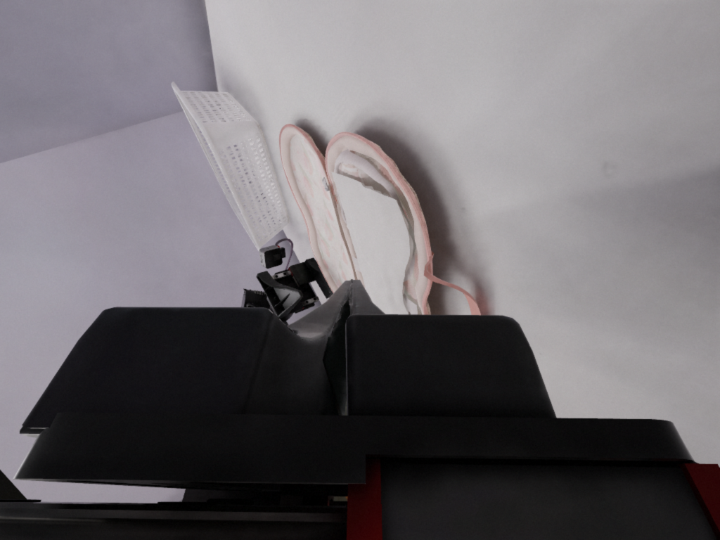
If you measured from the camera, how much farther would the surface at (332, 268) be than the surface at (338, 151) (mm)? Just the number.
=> 277
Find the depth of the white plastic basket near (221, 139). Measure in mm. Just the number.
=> 542
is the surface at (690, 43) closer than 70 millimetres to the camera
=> no
